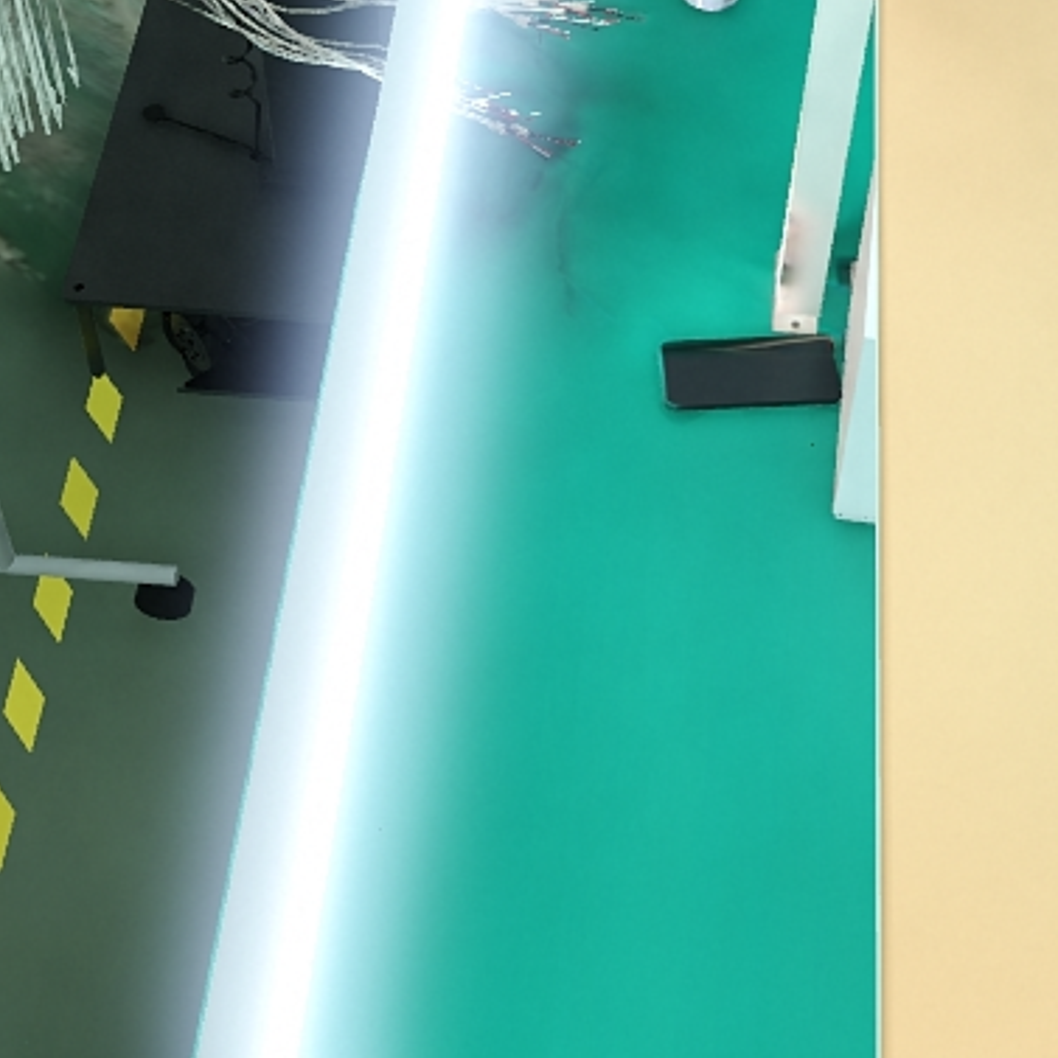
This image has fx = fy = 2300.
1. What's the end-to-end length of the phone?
~0.16 meters
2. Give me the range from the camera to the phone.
~2.07 meters
